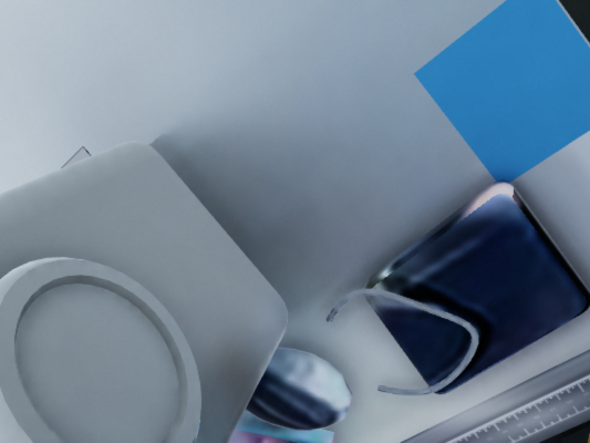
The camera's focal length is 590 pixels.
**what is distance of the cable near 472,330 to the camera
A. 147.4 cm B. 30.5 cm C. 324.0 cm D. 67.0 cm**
B

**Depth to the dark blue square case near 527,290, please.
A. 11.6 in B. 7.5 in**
A

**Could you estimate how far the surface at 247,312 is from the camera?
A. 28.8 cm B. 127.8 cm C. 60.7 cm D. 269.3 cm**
A

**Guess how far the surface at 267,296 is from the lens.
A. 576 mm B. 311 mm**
B

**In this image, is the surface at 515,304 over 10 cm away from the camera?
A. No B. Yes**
B

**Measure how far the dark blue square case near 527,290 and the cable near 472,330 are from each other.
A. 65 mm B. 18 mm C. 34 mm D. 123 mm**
C

